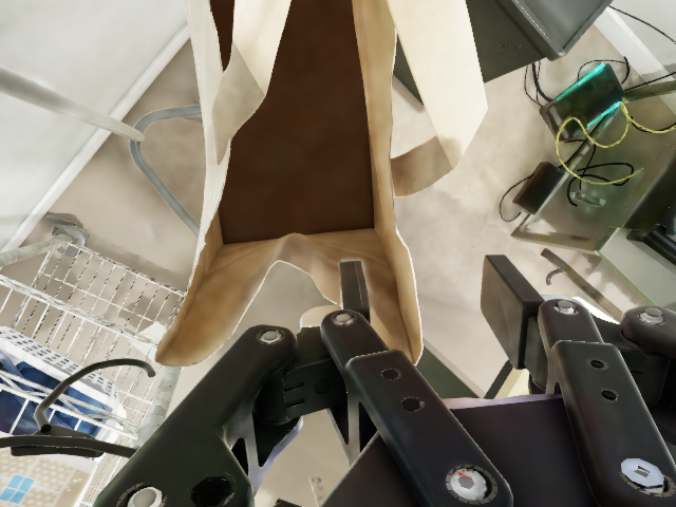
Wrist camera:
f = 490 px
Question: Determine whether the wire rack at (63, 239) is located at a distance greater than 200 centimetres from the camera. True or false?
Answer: False

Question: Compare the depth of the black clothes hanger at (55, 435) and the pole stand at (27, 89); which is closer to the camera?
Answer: The black clothes hanger

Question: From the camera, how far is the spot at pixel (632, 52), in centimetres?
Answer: 165.2 centimetres

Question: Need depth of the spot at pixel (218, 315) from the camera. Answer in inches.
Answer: 10.5 inches

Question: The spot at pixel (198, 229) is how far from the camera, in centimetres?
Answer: 138.7 centimetres

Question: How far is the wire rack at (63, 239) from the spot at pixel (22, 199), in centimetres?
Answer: 14.4 centimetres

